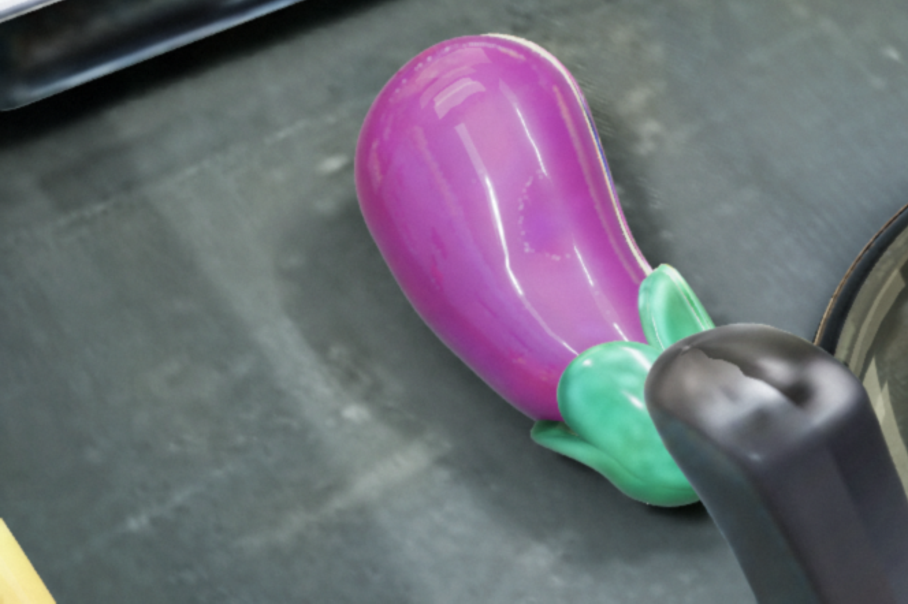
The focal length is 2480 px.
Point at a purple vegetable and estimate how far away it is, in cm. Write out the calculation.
Location: (555, 267)
Opposite edges: (414, 56), (659, 505)
Span in pixels = √((659 - 414)² + (505 - 56)²) = 511 px
Real span ≈ 7.1 cm
Distance from the camera = focal length × real span / span in pixels = 2480 × 7.1 / 511 = 34.5 cm
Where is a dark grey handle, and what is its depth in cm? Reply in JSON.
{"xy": [797, 493], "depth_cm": 17.3}
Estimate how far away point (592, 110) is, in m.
0.389
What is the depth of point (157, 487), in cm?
35.0
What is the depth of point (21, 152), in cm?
38.5
